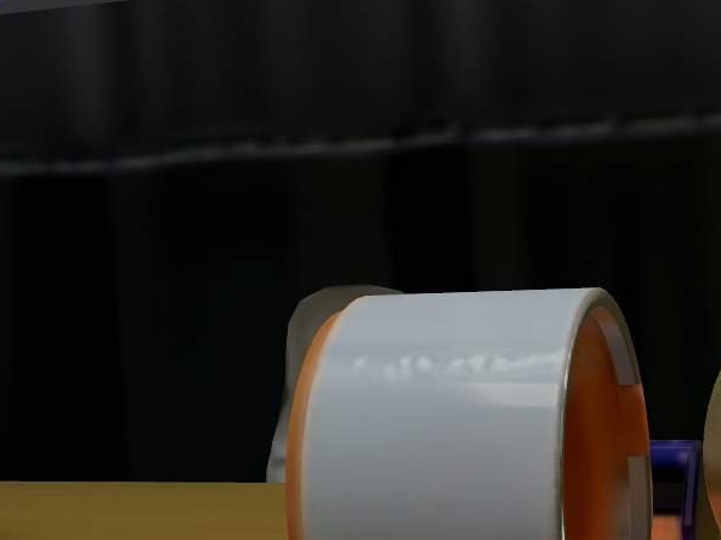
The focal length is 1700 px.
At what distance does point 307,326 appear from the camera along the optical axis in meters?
0.736

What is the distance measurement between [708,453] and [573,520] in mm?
34

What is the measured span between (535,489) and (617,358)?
0.071 m

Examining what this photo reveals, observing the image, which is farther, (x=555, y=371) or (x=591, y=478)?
(x=591, y=478)

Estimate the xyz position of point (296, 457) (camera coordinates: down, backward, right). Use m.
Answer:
(0.036, -0.325, -0.012)

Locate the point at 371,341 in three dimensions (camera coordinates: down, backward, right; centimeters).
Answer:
(1.4, -33.1, 0.2)

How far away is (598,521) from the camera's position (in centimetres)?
37.3

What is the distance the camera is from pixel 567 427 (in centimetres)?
37.5

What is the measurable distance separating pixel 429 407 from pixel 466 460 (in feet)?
0.043

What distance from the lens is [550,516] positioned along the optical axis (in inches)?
11.92

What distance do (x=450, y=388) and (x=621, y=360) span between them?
65 millimetres

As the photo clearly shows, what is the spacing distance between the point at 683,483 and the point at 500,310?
0.113 meters

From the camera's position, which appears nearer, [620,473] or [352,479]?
[352,479]

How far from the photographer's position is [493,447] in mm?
309

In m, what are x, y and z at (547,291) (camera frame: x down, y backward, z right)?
(0.004, -0.339, 0.037)

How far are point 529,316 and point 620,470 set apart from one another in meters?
0.064

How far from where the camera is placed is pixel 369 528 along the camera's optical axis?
0.315 m

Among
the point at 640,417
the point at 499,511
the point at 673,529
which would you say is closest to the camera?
the point at 499,511

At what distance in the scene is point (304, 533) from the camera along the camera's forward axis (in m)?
0.319

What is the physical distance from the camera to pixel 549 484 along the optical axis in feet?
0.995

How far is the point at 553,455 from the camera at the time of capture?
304mm

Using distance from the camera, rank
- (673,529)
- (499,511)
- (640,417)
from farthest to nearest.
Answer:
1. (673,529)
2. (640,417)
3. (499,511)
